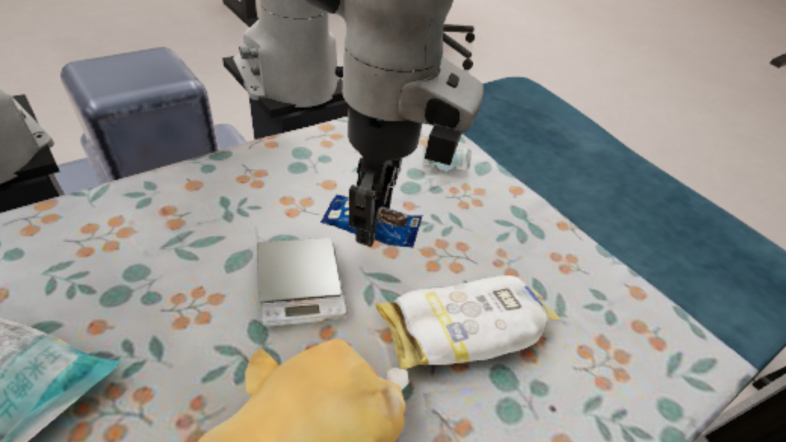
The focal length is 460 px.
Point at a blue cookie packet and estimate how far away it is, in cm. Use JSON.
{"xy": [407, 227], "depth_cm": 56.6}
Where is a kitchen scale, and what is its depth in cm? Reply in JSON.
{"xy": [304, 295], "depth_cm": 55.4}
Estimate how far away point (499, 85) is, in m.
0.98
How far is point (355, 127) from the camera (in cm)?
44.7
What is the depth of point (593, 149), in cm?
86.5
